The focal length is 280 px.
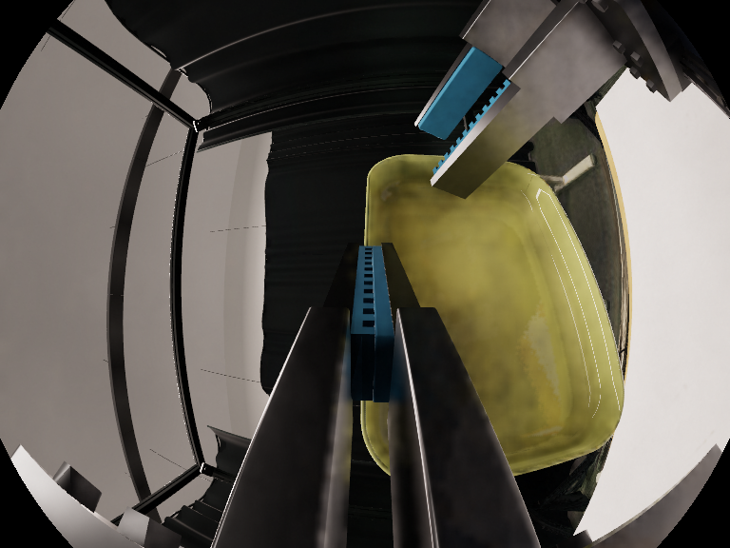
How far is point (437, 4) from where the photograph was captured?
78.8 centimetres

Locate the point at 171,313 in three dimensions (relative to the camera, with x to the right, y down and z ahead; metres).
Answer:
(-1.000, 0.204, 1.173)

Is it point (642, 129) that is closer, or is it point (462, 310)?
point (462, 310)

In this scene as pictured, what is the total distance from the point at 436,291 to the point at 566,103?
8.0 cm

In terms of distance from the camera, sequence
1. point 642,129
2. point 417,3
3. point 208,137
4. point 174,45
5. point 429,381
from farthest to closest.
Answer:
point 208,137 → point 174,45 → point 417,3 → point 642,129 → point 429,381

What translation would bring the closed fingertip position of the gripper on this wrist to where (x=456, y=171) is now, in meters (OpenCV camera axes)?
(0.031, -0.035, 0.002)

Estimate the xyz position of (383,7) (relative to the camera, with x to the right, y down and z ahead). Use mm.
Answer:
(85, -1218, 837)

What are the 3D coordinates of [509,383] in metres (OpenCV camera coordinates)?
(0.048, 0.036, 0.078)

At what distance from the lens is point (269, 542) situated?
0.035 ft

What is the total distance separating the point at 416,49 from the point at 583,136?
1018mm

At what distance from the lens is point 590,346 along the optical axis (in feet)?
0.242

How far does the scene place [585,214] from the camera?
1152mm

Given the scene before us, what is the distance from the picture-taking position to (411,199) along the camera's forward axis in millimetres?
124

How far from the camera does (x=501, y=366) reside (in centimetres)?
8.1

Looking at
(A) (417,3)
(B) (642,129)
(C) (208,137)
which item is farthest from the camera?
(C) (208,137)

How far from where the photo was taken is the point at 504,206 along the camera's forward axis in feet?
0.394

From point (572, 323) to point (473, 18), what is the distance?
0.127 m

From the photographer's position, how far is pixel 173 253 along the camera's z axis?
3.902 feet

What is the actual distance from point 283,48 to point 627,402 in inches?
70.32

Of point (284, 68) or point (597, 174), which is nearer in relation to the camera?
point (597, 174)

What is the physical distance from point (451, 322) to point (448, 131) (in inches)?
3.56

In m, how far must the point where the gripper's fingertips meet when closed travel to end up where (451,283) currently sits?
0.033

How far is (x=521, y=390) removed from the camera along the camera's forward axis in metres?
0.076

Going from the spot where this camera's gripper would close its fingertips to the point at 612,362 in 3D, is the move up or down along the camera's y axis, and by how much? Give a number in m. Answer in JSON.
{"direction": "down", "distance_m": 0.031}

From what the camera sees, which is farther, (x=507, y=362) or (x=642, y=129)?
(x=642, y=129)

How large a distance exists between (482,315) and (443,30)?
150.6cm

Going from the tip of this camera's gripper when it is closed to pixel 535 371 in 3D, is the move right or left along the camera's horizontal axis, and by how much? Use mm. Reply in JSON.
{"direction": "right", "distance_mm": 58}
